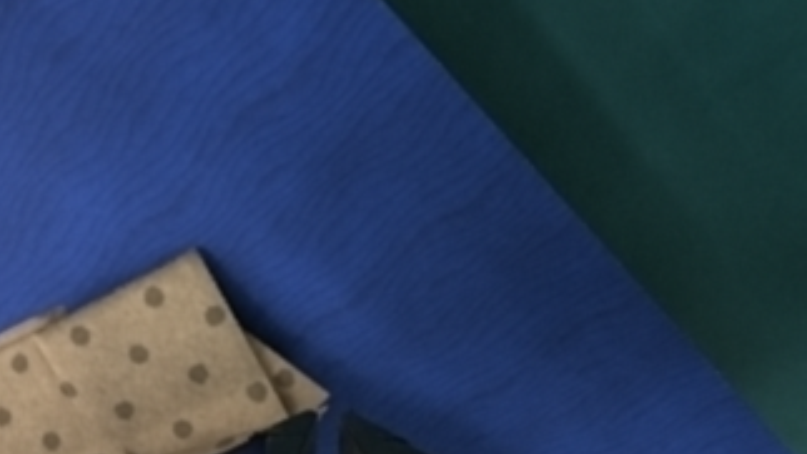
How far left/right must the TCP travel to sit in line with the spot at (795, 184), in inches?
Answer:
Around 10 in right.
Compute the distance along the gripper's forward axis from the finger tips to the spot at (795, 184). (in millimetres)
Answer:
The spot at (795, 184) is 177 mm ahead.
